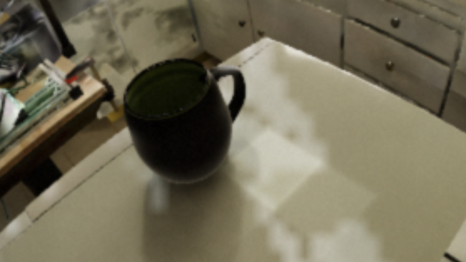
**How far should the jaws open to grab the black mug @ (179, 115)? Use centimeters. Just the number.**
10.6

